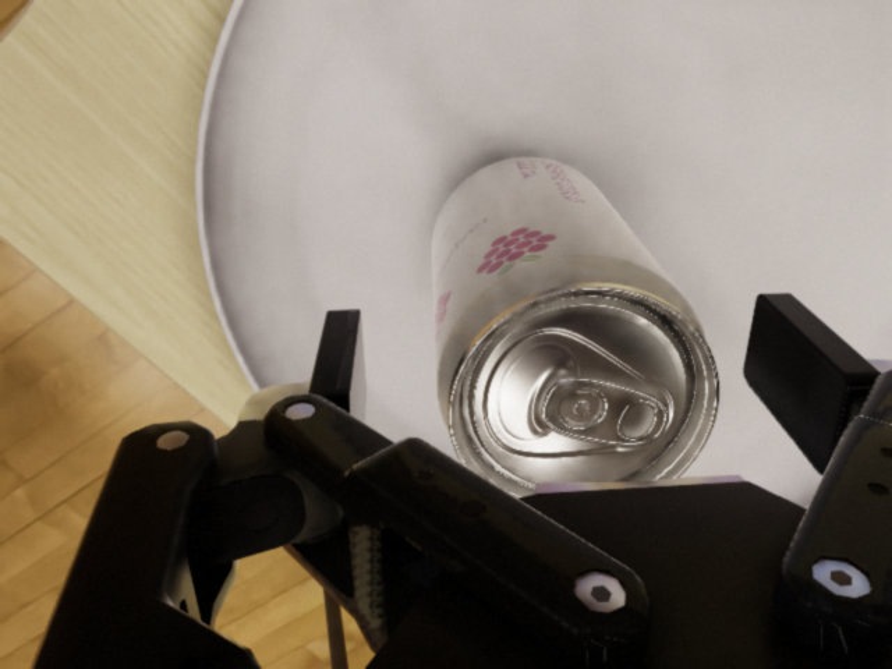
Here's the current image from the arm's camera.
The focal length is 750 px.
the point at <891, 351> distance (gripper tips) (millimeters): 161
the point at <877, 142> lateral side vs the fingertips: right
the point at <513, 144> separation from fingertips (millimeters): 75
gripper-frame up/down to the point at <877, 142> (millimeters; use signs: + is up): +23
